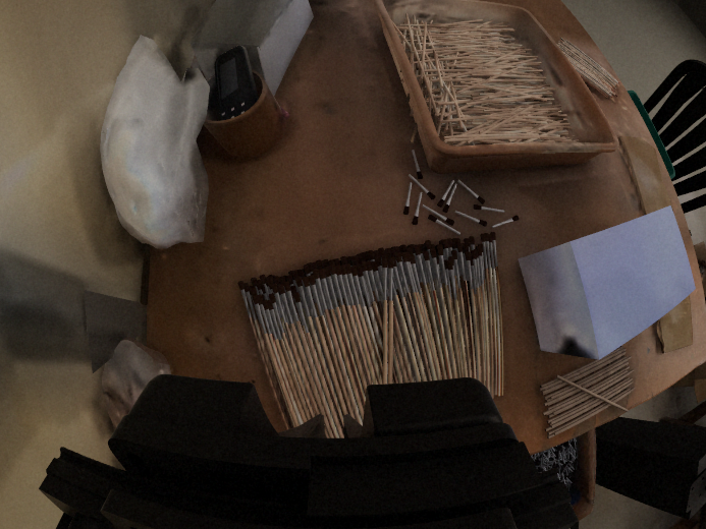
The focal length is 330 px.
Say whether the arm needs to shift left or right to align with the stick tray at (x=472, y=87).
The stick tray at (x=472, y=87)? right.

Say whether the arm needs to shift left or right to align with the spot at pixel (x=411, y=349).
The spot at pixel (x=411, y=349)? right.

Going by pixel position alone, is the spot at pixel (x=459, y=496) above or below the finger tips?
The spot at pixel (x=459, y=496) appears below the finger tips in the shot.

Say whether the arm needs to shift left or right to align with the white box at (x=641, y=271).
The white box at (x=641, y=271)? right.

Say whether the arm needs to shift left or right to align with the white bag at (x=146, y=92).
The white bag at (x=146, y=92)? left.

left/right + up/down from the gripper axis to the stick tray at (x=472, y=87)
Shift 0.179 m right and 0.196 m up.

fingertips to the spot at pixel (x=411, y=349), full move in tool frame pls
The TCP reaches the spot at pixel (x=411, y=349) after a tool-frame translation of 0.068 m right, 0.059 m down and 0.130 m forward.

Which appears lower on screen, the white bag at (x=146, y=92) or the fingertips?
The fingertips are lower in the photo.

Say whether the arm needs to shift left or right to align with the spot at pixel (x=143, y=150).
The spot at pixel (x=143, y=150)? left.

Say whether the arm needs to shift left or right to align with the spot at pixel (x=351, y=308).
The spot at pixel (x=351, y=308)? right.

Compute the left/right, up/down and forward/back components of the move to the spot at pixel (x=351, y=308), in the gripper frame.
The gripper should go 0.014 m right, 0.032 m down and 0.161 m forward.

